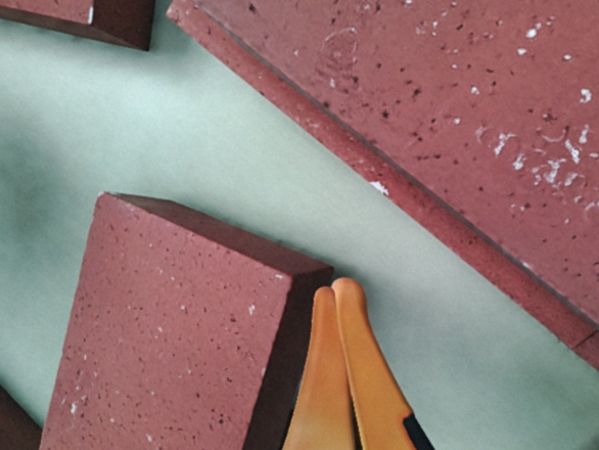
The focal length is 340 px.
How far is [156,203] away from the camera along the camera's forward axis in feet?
0.622

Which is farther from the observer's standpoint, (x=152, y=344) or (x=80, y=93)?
(x=80, y=93)

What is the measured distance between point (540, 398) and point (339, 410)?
22.0 cm

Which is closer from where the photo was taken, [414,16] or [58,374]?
[414,16]

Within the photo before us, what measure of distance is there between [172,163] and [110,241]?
6.6 centimetres

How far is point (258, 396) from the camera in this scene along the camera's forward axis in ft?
0.435

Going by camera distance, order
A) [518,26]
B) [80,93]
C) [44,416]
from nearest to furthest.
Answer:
[518,26] < [80,93] < [44,416]

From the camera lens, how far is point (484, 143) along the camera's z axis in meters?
0.097

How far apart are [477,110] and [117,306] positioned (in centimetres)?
17.3

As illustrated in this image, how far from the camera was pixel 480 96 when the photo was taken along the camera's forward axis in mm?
94

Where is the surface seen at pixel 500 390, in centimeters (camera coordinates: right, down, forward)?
(13.0, 10.7, 22.2)

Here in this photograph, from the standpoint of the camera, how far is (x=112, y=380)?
0.549ft

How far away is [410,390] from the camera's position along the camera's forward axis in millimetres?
230

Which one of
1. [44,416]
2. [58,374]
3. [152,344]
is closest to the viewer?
[152,344]

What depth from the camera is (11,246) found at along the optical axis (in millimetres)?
244

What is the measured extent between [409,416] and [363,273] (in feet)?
0.476

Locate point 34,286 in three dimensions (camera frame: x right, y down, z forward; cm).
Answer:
(-19.7, 4.6, 25.0)

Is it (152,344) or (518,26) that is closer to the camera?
(518,26)

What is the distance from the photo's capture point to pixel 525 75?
9.2 cm

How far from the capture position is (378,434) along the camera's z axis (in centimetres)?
6.8

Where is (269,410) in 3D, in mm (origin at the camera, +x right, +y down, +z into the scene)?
(-13, 82, 150)
